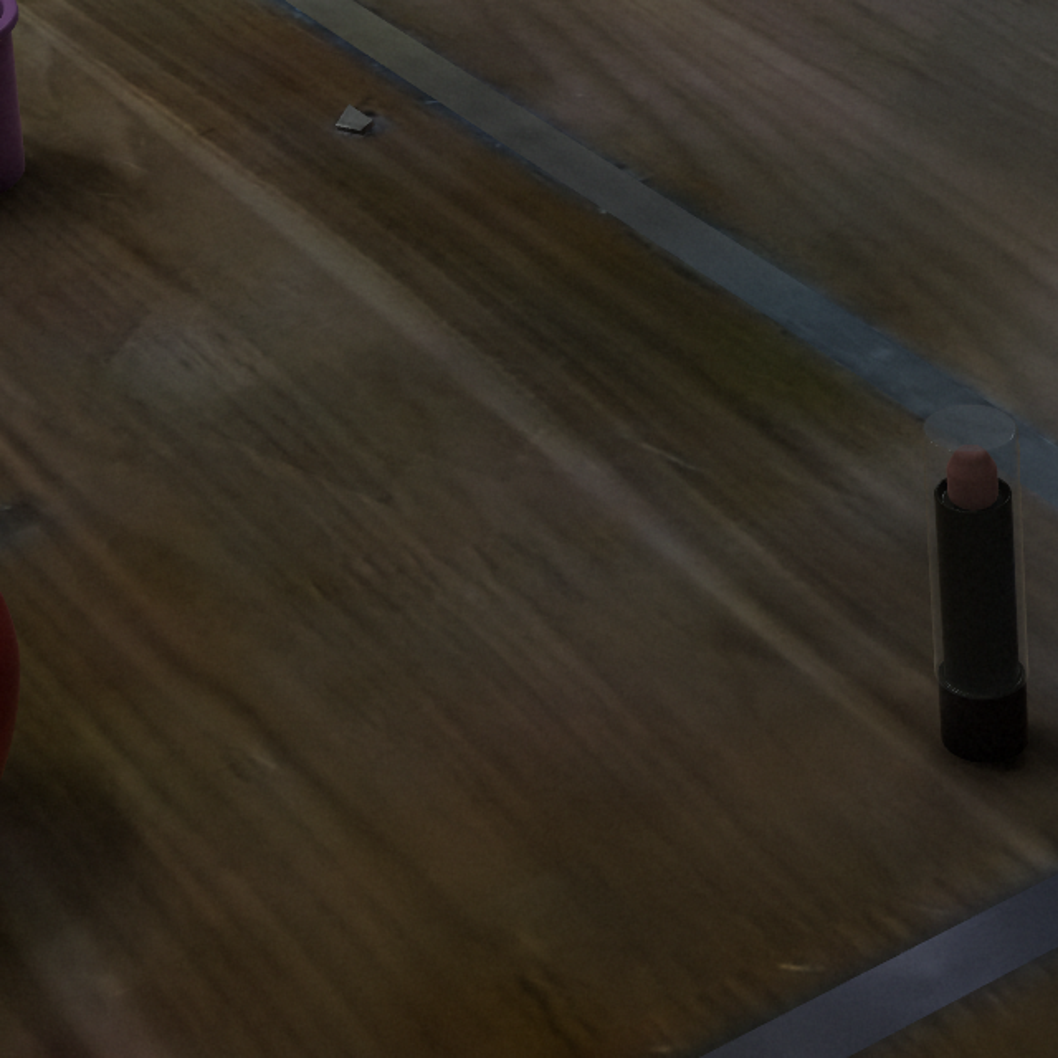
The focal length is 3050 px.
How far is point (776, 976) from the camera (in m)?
0.587
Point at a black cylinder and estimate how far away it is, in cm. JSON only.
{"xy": [974, 738], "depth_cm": 63.6}
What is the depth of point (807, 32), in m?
0.962
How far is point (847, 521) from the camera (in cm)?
72.1
